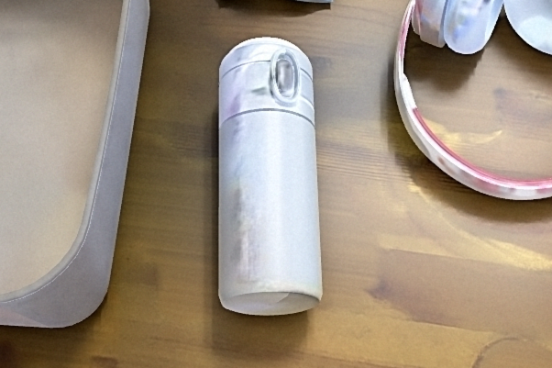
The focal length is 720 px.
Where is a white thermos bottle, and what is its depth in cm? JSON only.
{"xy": [267, 252], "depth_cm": 43.2}
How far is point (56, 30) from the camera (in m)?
0.56
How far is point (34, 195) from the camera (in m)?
0.52
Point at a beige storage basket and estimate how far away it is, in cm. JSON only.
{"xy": [13, 66], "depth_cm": 55.5}
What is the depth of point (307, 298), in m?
0.44
